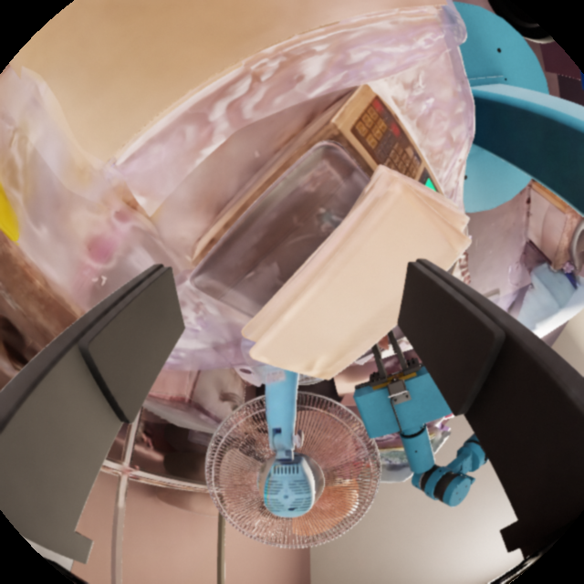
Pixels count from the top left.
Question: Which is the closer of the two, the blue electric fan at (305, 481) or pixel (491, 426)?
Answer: pixel (491, 426)

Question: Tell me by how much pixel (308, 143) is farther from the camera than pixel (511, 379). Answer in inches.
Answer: 7.0

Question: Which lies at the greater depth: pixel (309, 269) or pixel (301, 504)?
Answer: pixel (301, 504)

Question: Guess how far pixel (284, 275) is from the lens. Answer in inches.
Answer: 12.1

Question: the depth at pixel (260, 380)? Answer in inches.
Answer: 26.5

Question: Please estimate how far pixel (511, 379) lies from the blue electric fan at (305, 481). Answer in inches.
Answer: 17.3

